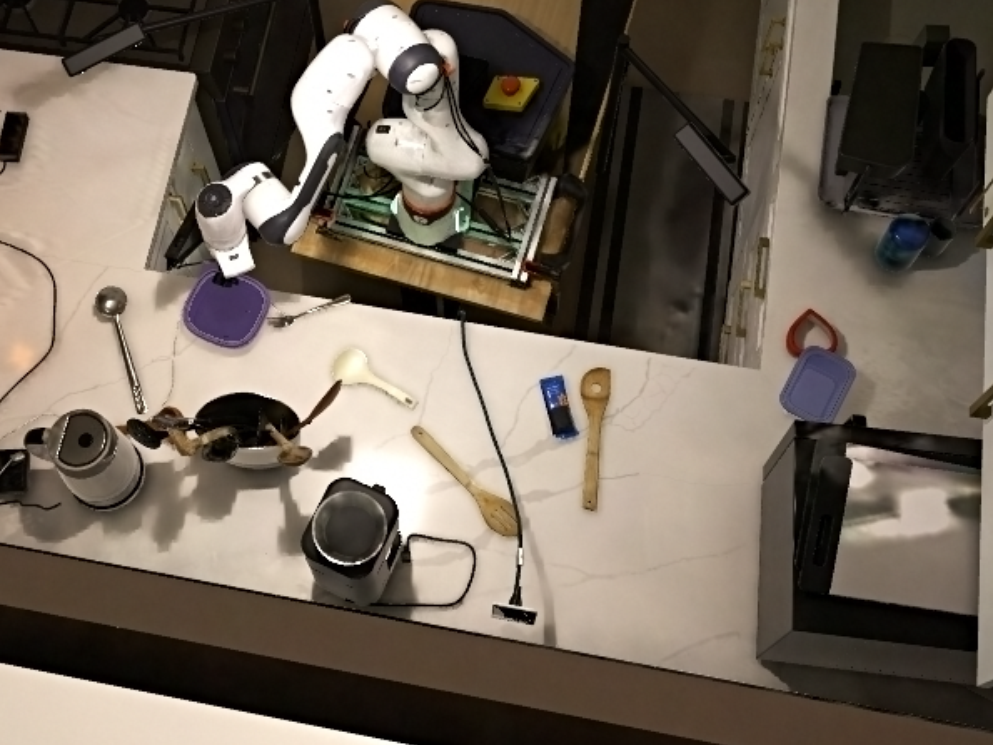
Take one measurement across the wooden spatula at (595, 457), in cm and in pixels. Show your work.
Physical size ≈ 30.1 cm
Endpoints: (595, 367), (595, 511)
Apparent size = 511 - 367 = 144 px
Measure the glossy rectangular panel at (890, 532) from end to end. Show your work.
Physical size ≈ 28.2 cm
Endpoints: (809, 521), (979, 545)
Apparent size = sqrt((979 - 809)^2 + (545 - 521)^2) = 172 px
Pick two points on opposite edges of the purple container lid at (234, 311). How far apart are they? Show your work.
Physical size ≈ 17.2 cm
Endpoints: (190, 292), (261, 324)
Apparent size = sqrt((261 - 190)^2 + (324 - 292)^2) = 78 px
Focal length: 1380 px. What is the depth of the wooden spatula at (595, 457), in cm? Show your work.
Depth = focal length * physical size / apparent size = 1380 * 30.1 / 144 = 288.5 cm
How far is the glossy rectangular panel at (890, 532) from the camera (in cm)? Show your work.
Depth = focal length * physical size / apparent size = 1380 * 28.2 / 172 = 226.3 cm
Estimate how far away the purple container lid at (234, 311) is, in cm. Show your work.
Depth = focal length * physical size / apparent size = 1380 * 17.2 / 78 = 304.3 cm
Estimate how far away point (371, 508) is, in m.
2.492
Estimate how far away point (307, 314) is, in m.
2.943
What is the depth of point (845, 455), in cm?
241.0
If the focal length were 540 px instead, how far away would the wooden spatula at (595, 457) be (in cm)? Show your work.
Depth = focal length * physical size / apparent size = 540 * 30.1 / 144 = 112.9 cm
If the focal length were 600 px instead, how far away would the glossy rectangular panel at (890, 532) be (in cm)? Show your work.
Depth = focal length * physical size / apparent size = 600 * 28.2 / 172 = 98.4 cm
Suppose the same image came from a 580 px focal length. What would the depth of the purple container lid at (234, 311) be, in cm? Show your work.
Depth = focal length * physical size / apparent size = 580 * 17.2 / 78 = 127.9 cm
